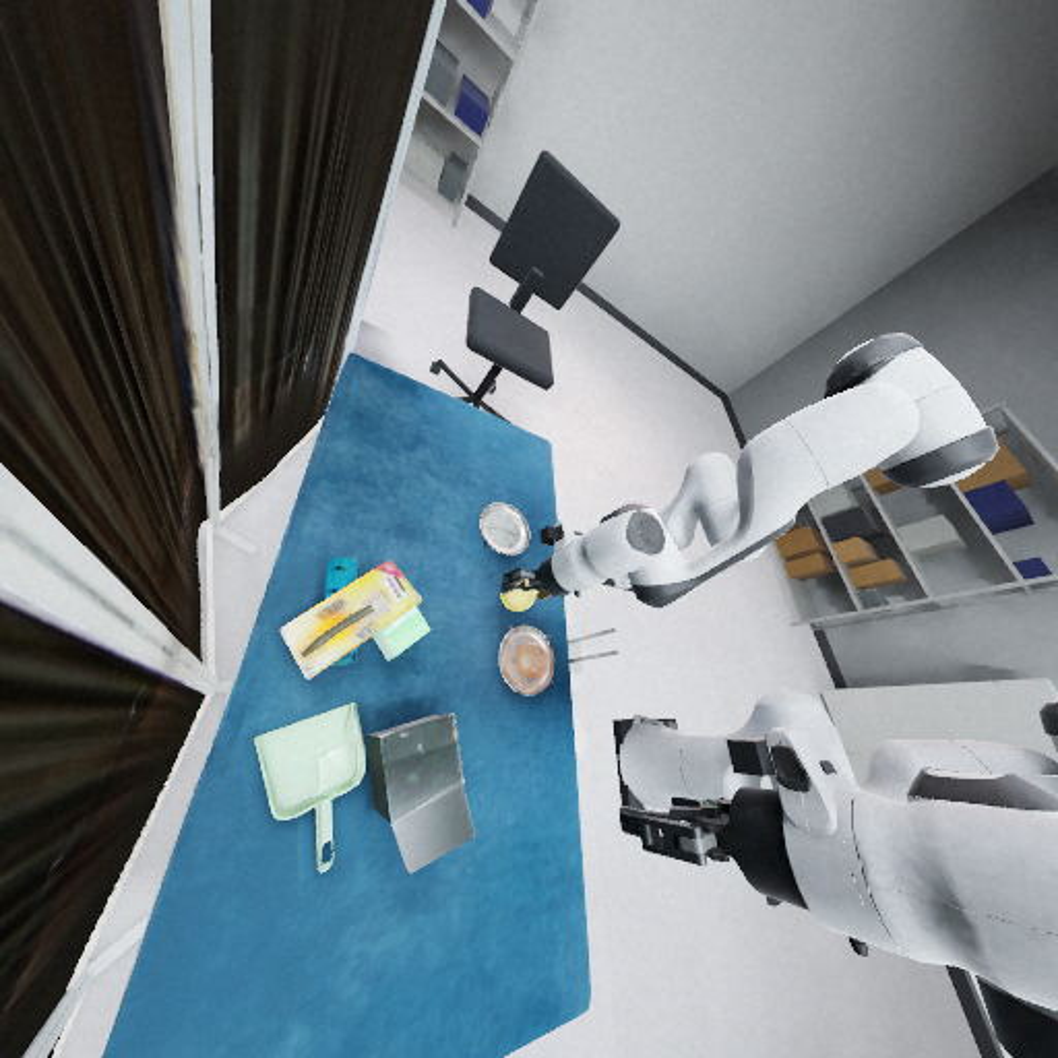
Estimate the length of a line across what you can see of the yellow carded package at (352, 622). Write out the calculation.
True size ≈ 8.8 cm
Opposite edges: (334, 595), (365, 640)
Size in the image = sqrt((365 - 334)^2 + (640 - 595)^2) = 55 px
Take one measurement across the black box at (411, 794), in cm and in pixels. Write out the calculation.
True size ≈ 12.1 cm
Opposite edges: (374, 801), (462, 786)
Size in the image = sqrt((462 - 374)^2 + (801 - 786)^2) = 89 px
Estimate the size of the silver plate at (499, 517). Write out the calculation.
True size ≈ 13.7 cm
Opposite edges: (484, 508), (524, 548)
Size in the image = sqrt((524 - 484)^2 + (548 - 508)^2) = 57 px
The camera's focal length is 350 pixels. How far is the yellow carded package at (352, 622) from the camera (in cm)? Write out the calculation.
Distance = focal length * true size / size in the image = 350 * 8.8 / 55 = 56.0 cm
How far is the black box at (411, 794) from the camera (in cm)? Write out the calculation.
Distance = focal length * true size / size in the image = 350 * 12.1 / 89 = 47.6 cm
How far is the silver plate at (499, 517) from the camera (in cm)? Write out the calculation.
Distance = focal length * true size / size in the image = 350 * 13.7 / 57 = 84.1 cm
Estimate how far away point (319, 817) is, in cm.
45.7
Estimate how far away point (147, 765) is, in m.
0.595
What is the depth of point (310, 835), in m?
0.462
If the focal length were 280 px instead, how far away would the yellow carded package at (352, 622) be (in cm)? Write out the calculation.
Distance = focal length * true size / size in the image = 280 * 8.8 / 55 = 44.8 cm
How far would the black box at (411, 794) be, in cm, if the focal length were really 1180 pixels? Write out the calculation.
Distance = focal length * true size / size in the image = 1180 * 12.1 / 89 = 160.4 cm
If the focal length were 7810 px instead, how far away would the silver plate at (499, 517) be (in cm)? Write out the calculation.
Distance = focal length * true size / size in the image = 7810 * 13.7 / 57 = 1877.1 cm
